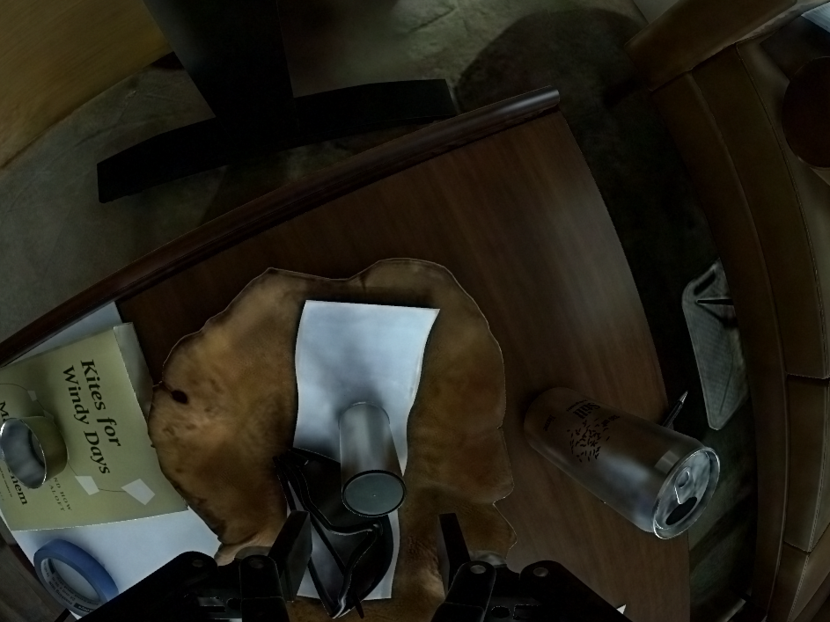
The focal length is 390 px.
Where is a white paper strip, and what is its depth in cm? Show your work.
Location: (342, 354)
Edge pixels: (295, 366), (417, 391)
Apparent size = sqrt((417 - 295)^2 + (391 - 366)^2) = 125 px
Physical size: about 7.9 cm
Distance from the camera = focal length * physical size / apparent size = 390 * 7.9 / 125 = 24.6 cm
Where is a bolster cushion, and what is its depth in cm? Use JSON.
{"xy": [806, 128], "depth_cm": 31.3}
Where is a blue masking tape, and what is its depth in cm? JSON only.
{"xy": [84, 565], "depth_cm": 19.7}
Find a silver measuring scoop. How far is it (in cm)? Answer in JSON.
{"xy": [34, 457], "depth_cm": 18.5}
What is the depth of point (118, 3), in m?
0.65
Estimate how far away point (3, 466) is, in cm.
17.8
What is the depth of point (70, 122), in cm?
60.6
